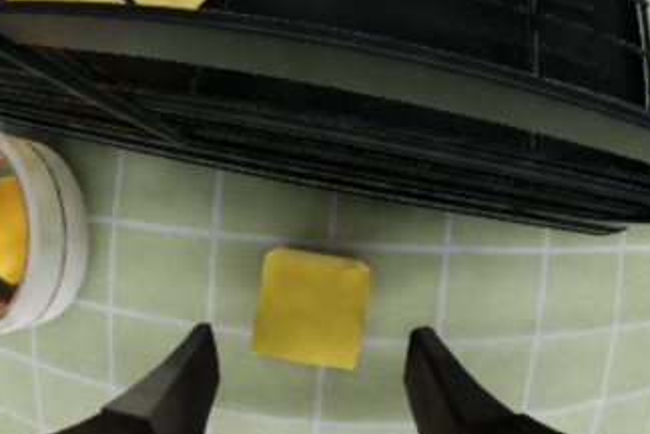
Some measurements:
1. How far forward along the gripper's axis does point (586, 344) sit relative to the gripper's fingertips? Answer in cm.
2.5
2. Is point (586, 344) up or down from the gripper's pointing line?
down
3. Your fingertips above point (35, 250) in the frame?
No
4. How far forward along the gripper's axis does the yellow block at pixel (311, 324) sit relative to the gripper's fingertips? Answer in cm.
0.7
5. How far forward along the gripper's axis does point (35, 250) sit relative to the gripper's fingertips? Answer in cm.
1.5
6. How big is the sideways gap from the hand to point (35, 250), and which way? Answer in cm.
left: 10.6
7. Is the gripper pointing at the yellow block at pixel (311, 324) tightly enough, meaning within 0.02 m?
Yes
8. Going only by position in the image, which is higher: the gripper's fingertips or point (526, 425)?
The gripper's fingertips
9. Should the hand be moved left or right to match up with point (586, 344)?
right
